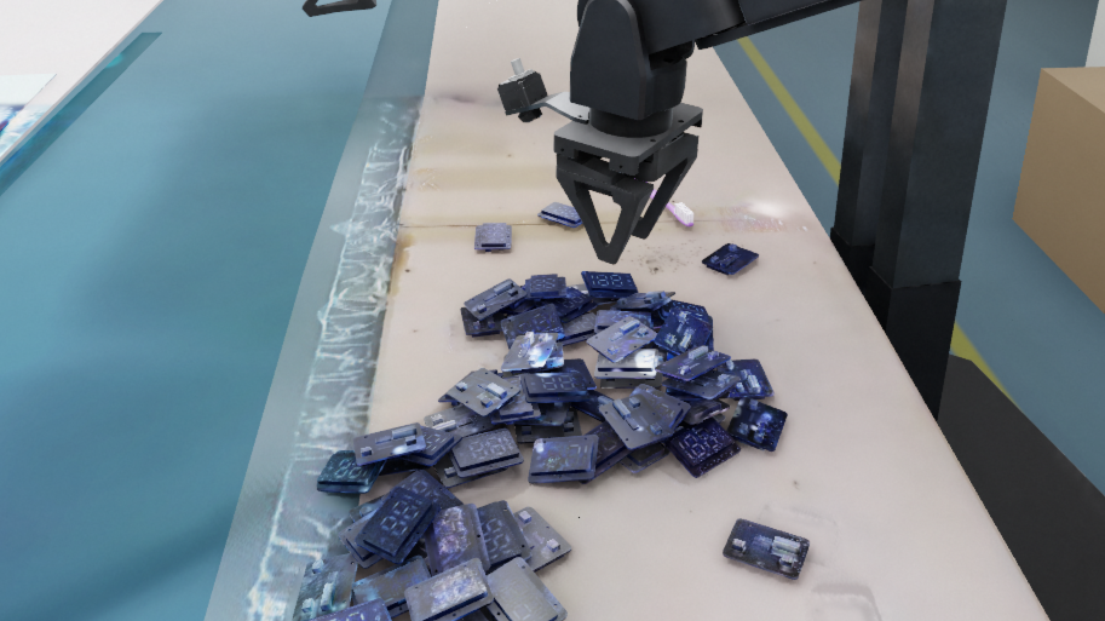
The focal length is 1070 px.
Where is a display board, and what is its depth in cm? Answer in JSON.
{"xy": [432, 610], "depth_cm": 55.6}
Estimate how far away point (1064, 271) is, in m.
2.325
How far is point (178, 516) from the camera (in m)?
0.664
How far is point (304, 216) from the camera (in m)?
1.036
